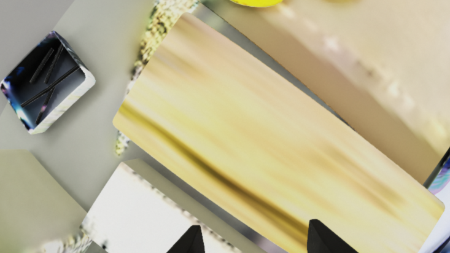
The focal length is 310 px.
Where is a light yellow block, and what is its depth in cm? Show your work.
Position in the image: (252, 142)
Edges: (238, 219), (320, 104)
Apparent size = √((320 − 238)² + (219 − 104)²) = 141 px
True size ≈ 7.1 cm
Distance = focal length × true size ÷ apparent size = 310 × 7.1 ÷ 141 = 15.6 cm
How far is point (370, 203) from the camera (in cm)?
15.5
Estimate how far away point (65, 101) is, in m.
0.166
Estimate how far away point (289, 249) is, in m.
0.154
